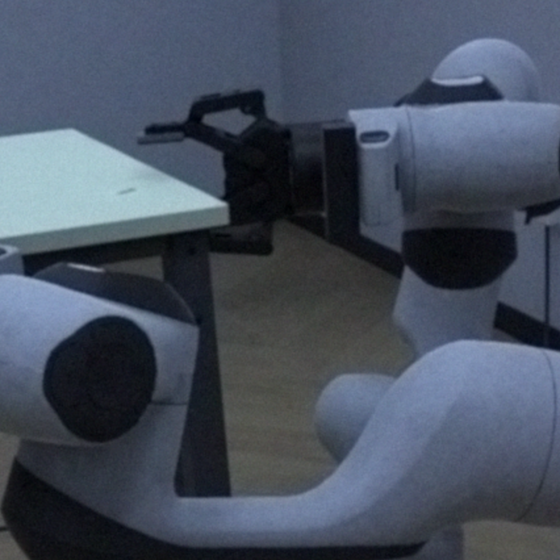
Prompt: Which is the far one, point (191, 253) or point (402, 246)?
a: point (402, 246)
b: point (191, 253)
Response: a

Prompt: Of point (312, 146) and point (543, 226), which sits deeper in the scene?
a: point (312, 146)
b: point (543, 226)
Response: b

Prompt: What's the camera's distance to point (526, 366)?
a: 51.7 cm
b: 186.9 cm
c: 98.3 cm
Response: c

Prompt: Point (350, 510) is how far from the camera?
a: 51.2 cm
b: 27.1 cm
c: 182.8 cm
d: 96.7 cm
Response: d

